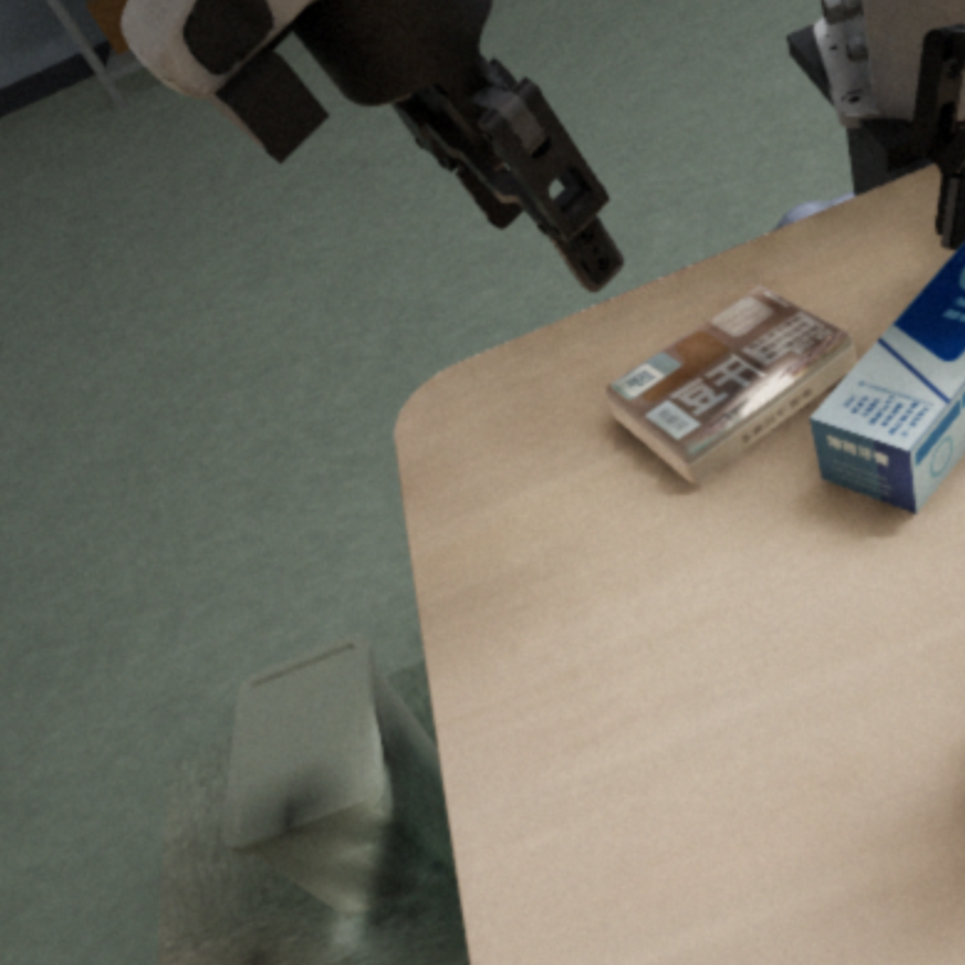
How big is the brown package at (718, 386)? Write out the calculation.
True size ≈ 11.7 cm
Edges: (643, 441), (816, 315)
Size in the image = √((816 - 643)² + (441 - 315)²) = 214 px
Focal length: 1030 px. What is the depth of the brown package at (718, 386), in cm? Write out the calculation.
Depth = focal length × true size / size in the image = 1030 × 11.7 / 214 = 56.3 cm
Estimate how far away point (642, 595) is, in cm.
51.6
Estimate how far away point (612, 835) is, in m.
0.440
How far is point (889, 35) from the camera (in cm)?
64.8
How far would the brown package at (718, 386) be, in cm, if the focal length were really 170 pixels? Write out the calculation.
Depth = focal length × true size / size in the image = 170 × 11.7 / 214 = 9.3 cm
